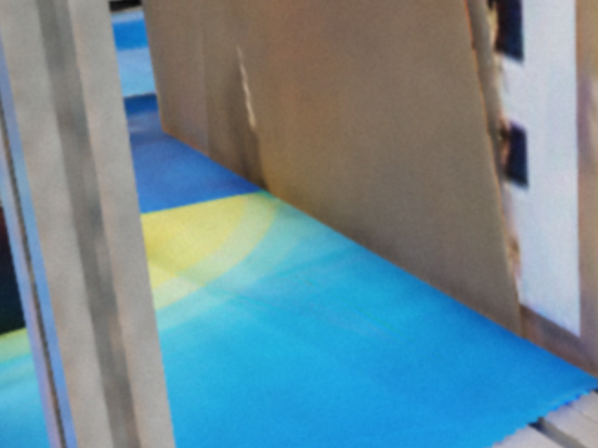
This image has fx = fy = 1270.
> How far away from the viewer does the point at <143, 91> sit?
104.3 centimetres
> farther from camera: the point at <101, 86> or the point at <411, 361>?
the point at <411, 361>
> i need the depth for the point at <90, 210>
35.2 centimetres
